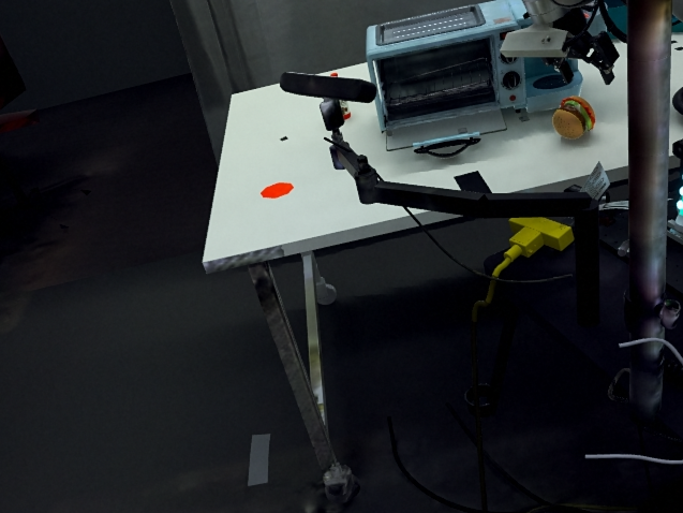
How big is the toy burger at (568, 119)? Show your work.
Physical span ≈ 7.8 cm
Edge pixels: (555, 129), (590, 105)
Span in pixels = sqrt((590 - 555)^2 + (129 - 105)^2) = 42 px
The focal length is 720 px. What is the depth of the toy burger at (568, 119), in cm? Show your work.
Depth = focal length * physical span / span in pixels = 720 * 7.8 / 42 = 133.7 cm
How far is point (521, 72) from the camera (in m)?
1.517
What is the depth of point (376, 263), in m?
2.644
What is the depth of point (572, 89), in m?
1.546
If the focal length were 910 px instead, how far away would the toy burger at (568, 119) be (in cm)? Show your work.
Depth = focal length * physical span / span in pixels = 910 * 7.8 / 42 = 169.0 cm
